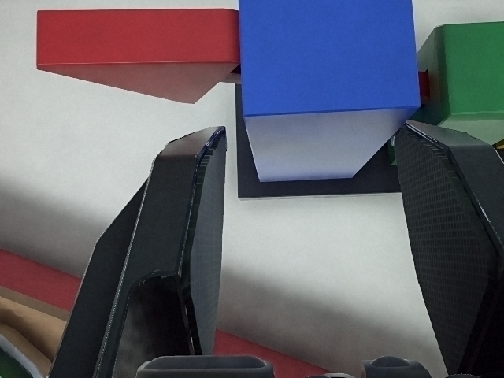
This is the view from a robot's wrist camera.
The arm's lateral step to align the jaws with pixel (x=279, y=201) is 3 mm left.
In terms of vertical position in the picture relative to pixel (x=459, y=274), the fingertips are further up.
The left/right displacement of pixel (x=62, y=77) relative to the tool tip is 81 mm left.
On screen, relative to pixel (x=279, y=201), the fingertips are higher.
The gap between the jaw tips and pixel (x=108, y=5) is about 113 mm.
